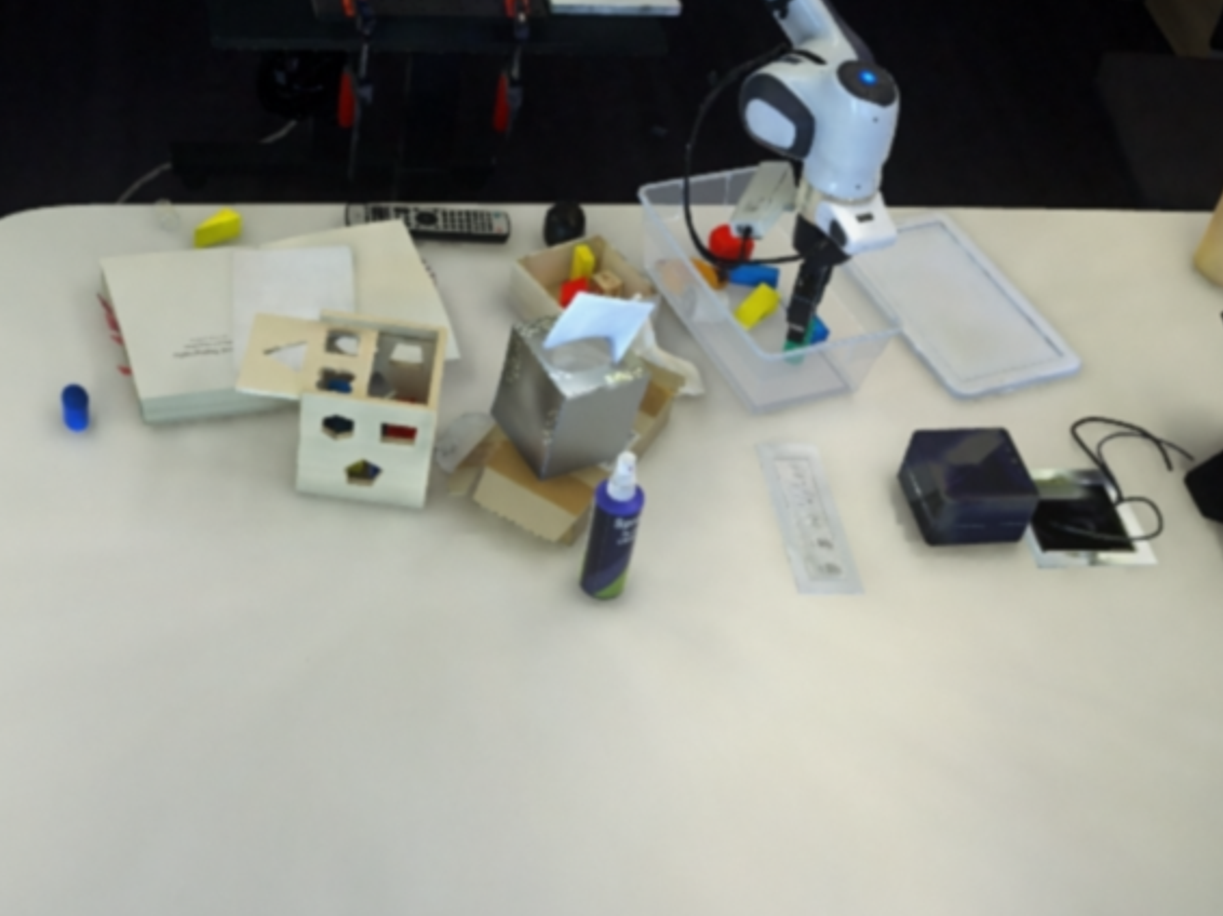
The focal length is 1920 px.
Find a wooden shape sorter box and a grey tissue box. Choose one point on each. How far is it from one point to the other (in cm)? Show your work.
Wooden shape sorter box: at (333, 364), depth ≈ 202.2 cm
Grey tissue box: at (590, 418), depth ≈ 201.9 cm
Offset across the image ≈ 27.7 cm
Depth offset = 202.2 − 201.9 = 0.3 cm
Straight-line distance = √(offset across the image² + depth offset²) = √(27.7² + 0.3²) = 27.7 cm
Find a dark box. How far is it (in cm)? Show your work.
Position in the image: (977, 472)
Edge pixels: (903, 489), (1034, 482)
Size in the image = √((1034 − 903)² + (489 − 482)²) = 131 px
Physical size ≈ 14.7 cm
Distance from the camera = focal length × physical size ÷ size in the image = 1920 × 14.7 ÷ 131 = 215.5 cm
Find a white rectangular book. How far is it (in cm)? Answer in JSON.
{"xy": [178, 327], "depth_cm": 215.7}
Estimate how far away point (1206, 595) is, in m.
2.156
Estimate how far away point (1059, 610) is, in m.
2.105
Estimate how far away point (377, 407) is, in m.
1.974
